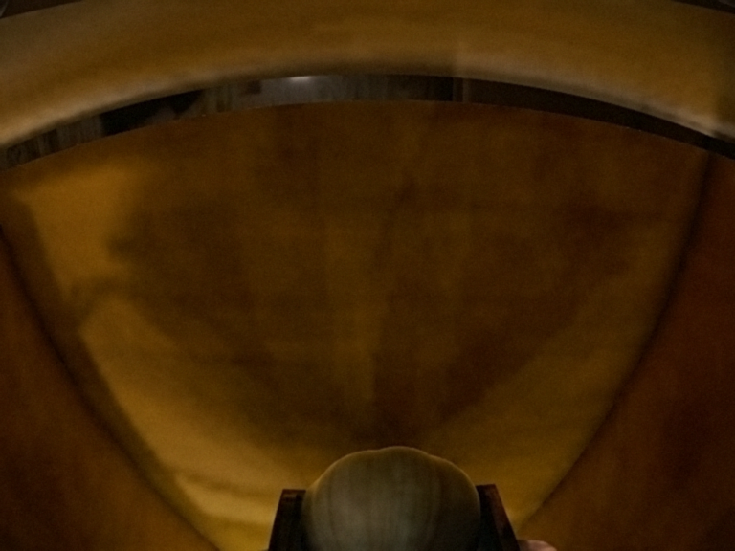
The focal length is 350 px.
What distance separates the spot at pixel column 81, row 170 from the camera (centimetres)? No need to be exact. The camera is 7 centimetres from the spot at pixel column 81, row 170.
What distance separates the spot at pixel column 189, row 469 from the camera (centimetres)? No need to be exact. The camera is 14 centimetres from the spot at pixel column 189, row 469.
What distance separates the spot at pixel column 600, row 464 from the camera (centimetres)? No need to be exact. The camera is 12 centimetres from the spot at pixel column 600, row 464.
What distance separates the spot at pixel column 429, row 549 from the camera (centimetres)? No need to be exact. The camera is 7 centimetres from the spot at pixel column 429, row 549.
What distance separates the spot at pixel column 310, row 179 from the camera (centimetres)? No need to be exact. The camera is 7 centimetres from the spot at pixel column 310, row 179.
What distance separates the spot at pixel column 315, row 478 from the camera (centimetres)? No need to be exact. The camera is 14 centimetres from the spot at pixel column 315, row 478.
